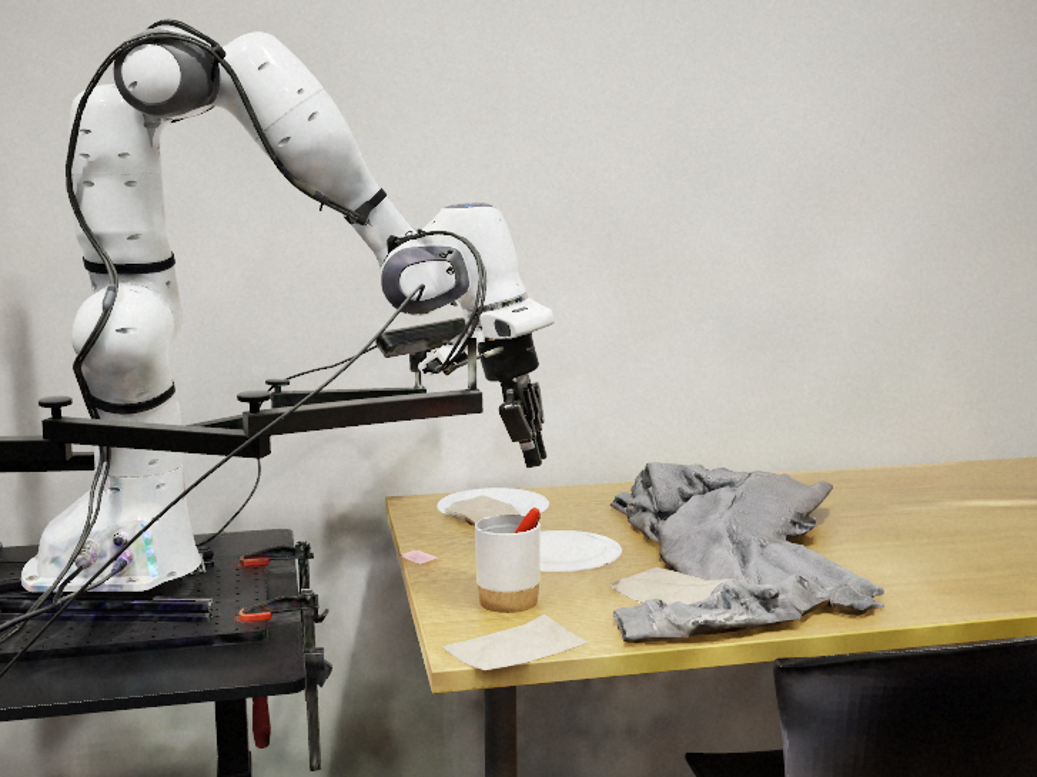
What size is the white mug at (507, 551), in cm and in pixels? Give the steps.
Actual size ≈ 13.9 cm
Endpoints: (507, 515), (507, 612)
Size in the image = 612 - 515 = 97 px
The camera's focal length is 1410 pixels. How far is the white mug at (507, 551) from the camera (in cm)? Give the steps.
Distance = focal length · actual size / size in the image = 1410 · 13.9 / 97 = 202.1 cm
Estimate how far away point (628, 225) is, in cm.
249.2
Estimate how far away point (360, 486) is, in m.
2.464
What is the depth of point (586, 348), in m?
2.519
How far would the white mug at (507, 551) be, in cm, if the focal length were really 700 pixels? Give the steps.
Distance = focal length · actual size / size in the image = 700 · 13.9 / 97 = 100.3 cm
